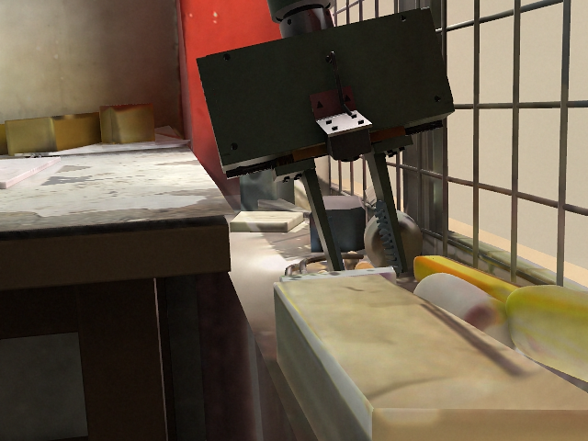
the small brown-yellow block at x=135, y=125_width - 5.9 centimeters.
the small brown-yellow block at x=135, y=125 or the metal grille farther away - The small brown-yellow block.
the small wood block at x=282, y=222 distance from viewpoint - 70.9 centimeters.
the metal grille at x=564, y=107 to the small brown-yellow block at x=135, y=125 dist - 84.4 centimeters.
